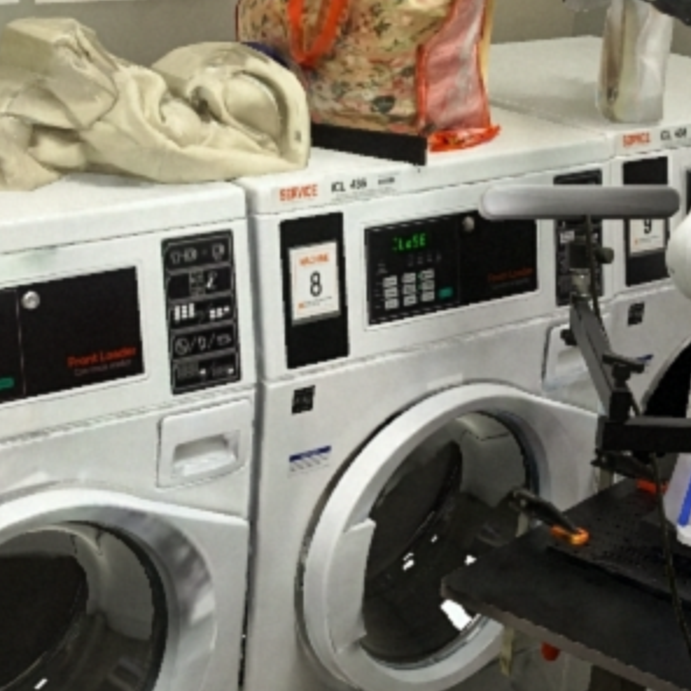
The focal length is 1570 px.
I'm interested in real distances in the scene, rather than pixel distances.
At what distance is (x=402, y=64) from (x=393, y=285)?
301 mm

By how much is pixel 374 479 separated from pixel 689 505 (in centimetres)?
45.3

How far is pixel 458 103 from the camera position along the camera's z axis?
7.415ft

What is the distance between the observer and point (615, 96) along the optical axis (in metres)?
2.47

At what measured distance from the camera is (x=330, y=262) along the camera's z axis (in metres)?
2.07

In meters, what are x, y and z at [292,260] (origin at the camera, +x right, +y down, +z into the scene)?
(-0.068, -0.110, 2.024)

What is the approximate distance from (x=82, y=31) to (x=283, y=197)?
0.34 meters

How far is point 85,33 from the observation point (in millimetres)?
2006

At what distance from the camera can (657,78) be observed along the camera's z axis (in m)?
2.47

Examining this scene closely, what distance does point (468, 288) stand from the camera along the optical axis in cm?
224.4

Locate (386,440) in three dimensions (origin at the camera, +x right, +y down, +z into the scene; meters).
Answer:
(0.055, 0.129, 2.173)

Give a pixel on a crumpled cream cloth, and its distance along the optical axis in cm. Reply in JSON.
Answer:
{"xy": [85, 117], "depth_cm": 190.3}

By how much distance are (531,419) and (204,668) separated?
630 millimetres

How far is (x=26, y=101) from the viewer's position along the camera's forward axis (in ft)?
6.30

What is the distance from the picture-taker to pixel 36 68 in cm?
193.7
